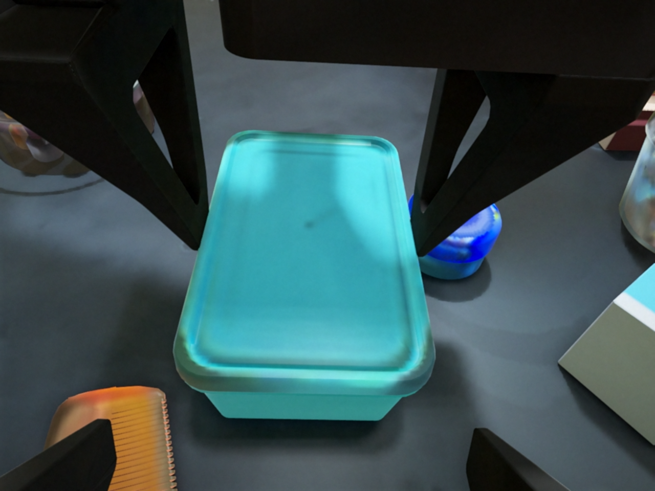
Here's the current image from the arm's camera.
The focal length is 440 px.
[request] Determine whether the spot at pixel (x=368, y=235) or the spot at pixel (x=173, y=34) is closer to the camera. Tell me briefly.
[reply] The spot at pixel (x=173, y=34) is closest.
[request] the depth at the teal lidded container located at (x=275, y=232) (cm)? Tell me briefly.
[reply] Roughly 14.1 centimeters from the viewpoint.
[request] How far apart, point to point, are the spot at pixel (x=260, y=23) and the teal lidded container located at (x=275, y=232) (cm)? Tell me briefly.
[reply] Close to 8.4 centimeters.
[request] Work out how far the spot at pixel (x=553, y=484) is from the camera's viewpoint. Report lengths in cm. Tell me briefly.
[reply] I'd estimate 7.9 centimeters.
